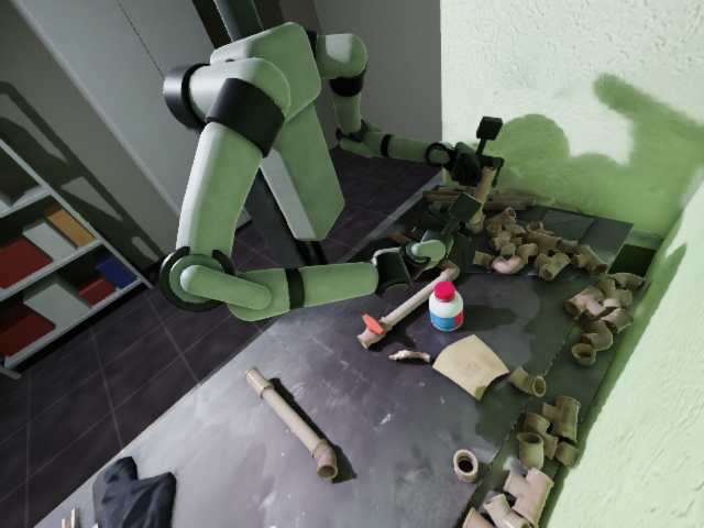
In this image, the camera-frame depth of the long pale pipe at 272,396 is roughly 62 centimetres.
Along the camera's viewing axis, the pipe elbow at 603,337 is 56 centimetres out.
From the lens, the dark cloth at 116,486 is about 59 centimetres away.
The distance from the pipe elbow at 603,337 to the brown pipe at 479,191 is 36 centimetres.
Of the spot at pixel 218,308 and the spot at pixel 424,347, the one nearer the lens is the spot at pixel 424,347.
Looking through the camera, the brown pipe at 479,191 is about 62 centimetres away.
